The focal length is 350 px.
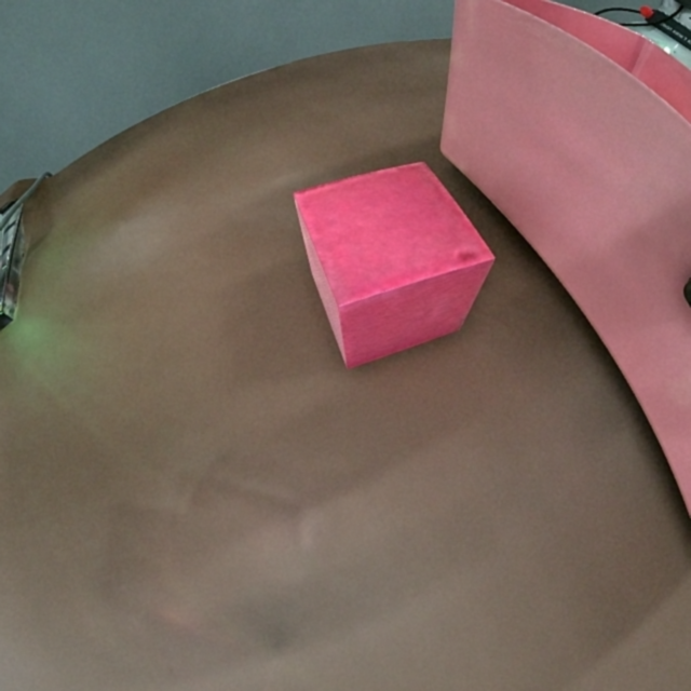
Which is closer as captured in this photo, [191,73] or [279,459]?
[279,459]

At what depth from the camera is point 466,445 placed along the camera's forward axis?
5.86 inches

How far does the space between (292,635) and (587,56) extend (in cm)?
25.0

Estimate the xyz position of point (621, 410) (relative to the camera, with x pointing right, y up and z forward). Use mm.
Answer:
(150, -36, 148)

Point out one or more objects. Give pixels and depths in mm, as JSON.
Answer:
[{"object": "pink cube", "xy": [379, 235], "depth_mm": 122}]

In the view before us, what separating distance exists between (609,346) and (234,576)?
201mm

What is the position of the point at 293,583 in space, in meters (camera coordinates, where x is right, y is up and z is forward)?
(-0.023, -0.104, 0.128)

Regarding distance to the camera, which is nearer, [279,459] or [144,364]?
[279,459]

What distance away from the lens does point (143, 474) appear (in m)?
0.149

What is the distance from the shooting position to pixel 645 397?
117 millimetres

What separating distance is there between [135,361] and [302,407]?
0.335ft

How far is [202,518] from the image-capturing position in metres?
0.141

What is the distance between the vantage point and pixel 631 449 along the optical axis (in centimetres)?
13.9

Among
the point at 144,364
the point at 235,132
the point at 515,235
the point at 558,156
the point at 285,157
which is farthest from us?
the point at 235,132

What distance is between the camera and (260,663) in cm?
11.1

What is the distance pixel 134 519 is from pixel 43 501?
0.249ft

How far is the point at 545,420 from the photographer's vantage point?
0.150m

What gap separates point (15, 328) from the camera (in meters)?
0.192
